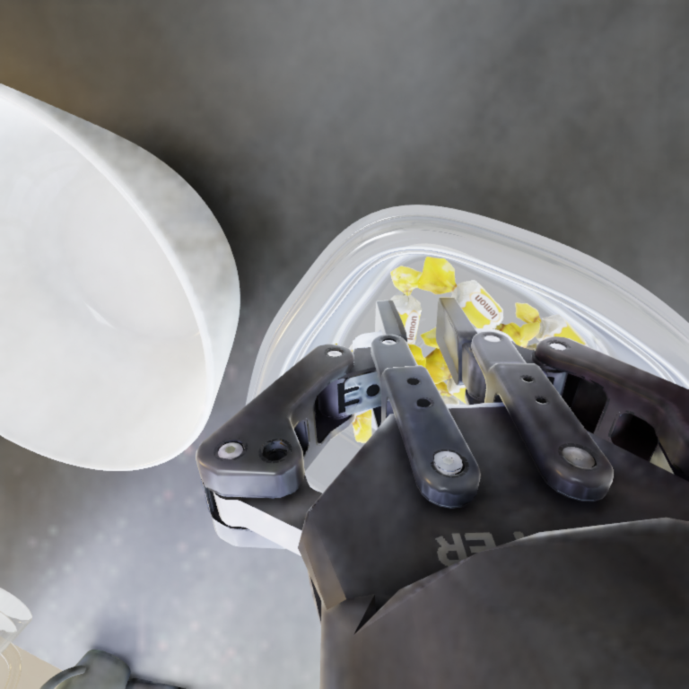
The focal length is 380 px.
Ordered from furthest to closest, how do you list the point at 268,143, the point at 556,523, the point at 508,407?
the point at 268,143 → the point at 508,407 → the point at 556,523

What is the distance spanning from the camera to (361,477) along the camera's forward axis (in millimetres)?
79

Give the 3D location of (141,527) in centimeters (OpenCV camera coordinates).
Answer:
(-18.7, 16.8, 34.9)

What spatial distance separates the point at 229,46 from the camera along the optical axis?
15.6 cm

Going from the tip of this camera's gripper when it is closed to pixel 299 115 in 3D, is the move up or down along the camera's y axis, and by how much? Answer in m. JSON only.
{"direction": "up", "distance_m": 0.087}

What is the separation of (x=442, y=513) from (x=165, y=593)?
45.6 cm

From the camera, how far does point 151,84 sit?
16.9cm

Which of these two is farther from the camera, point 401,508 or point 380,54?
point 380,54

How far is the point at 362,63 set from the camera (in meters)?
0.149

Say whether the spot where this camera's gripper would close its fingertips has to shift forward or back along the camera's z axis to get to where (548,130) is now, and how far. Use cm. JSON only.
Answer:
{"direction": "back", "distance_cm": 2.4}

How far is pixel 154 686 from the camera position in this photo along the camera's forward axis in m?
0.530

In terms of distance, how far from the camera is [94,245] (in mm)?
206

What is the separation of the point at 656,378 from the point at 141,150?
0.189m

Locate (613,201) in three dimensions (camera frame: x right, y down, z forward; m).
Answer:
(0.109, -0.058, 0.154)

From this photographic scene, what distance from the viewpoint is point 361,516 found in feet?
0.234

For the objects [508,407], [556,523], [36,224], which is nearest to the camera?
[556,523]

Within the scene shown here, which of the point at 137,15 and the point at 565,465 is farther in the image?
the point at 137,15

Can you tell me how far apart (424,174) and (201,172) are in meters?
0.106

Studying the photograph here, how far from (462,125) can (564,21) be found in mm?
43

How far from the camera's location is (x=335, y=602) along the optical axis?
0.060 meters

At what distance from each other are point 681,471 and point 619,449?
0.016 metres

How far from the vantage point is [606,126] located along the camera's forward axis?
14.3 centimetres

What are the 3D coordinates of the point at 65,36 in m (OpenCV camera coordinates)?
(-0.123, -0.135, 0.167)

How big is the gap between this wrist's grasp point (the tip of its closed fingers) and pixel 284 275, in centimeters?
7.4

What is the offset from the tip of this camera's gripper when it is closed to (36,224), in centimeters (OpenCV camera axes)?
(-19.4, -5.2, 3.0)

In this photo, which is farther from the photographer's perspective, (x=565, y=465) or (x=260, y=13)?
(x=260, y=13)

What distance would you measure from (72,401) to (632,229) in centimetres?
28.0
